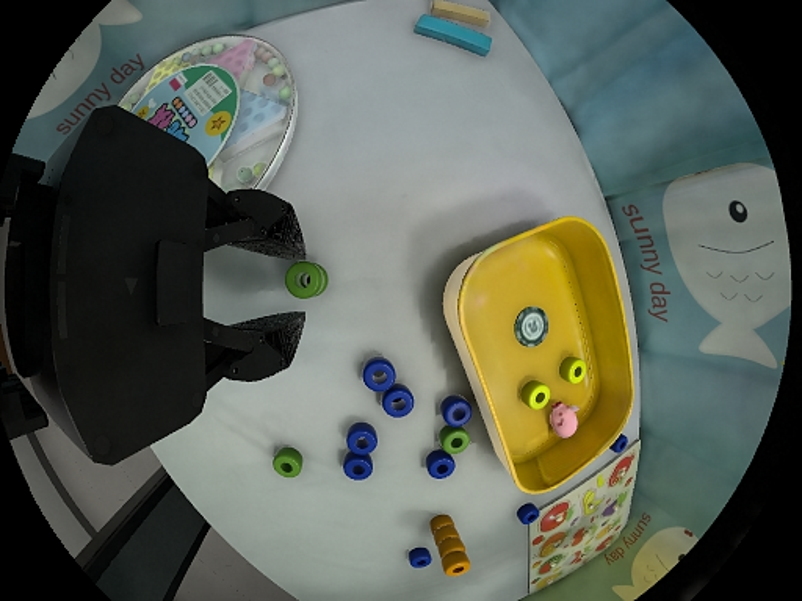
[request] What's the horizontal offset of the blue bead at (368, 370) from the tool tip in this view?
a. right 4 centimetres
b. left 4 centimetres
[reply] a
[request] Checking alignment with the green bead at (295, 462): does the arm go left or right?
a. right
b. left
[reply] b
[request] how much left or right till im lined up with the teal block at (475, 39)
a. right 16 centimetres
b. left 16 centimetres
[reply] a
[request] closest to fingertips? the green white poker chip / the yellow box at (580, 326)
a. the yellow box
b. the green white poker chip
[reply] b
[request] Before grasping the surface at (569, 61), does the gripper need to go left?
a. Yes
b. No
[reply] b
[request] How far across, left or right, is the surface at (605, 326) from the jaws?
a. right 28 centimetres
b. left 28 centimetres
[reply] a
[request] Which direction along the image's vertical axis must the gripper shift to point at the blue bead at (368, 370)?
a. up
b. down
[reply] b
[request] to point at the surface at (326, 332) how must the gripper move in left right and up down
a. right 0 centimetres, then down 4 centimetres
b. right 0 centimetres, then up 4 centimetres
[reply] a
